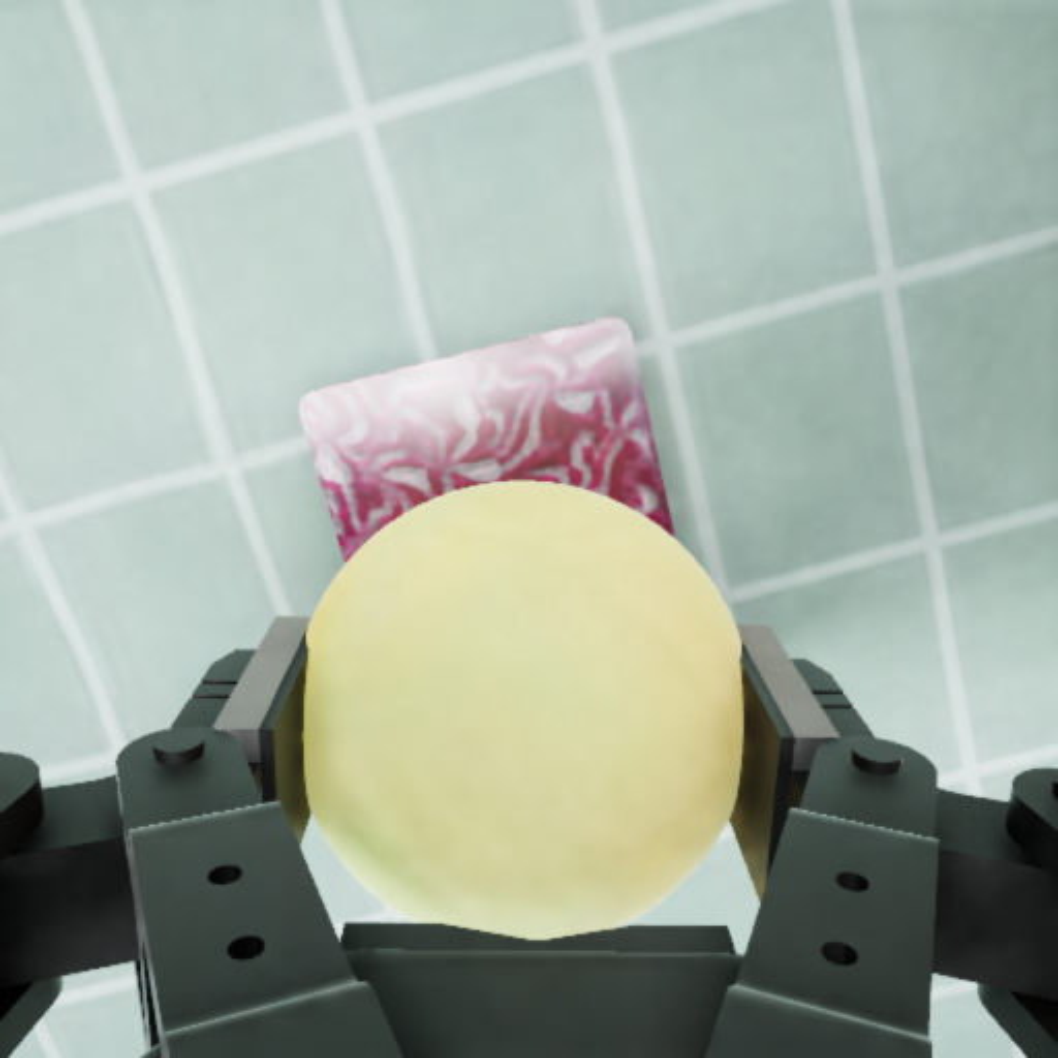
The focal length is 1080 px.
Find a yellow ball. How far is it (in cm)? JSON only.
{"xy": [577, 730], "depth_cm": 12.0}
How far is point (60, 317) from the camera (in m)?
0.179
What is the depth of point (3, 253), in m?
0.177
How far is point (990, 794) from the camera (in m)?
0.207
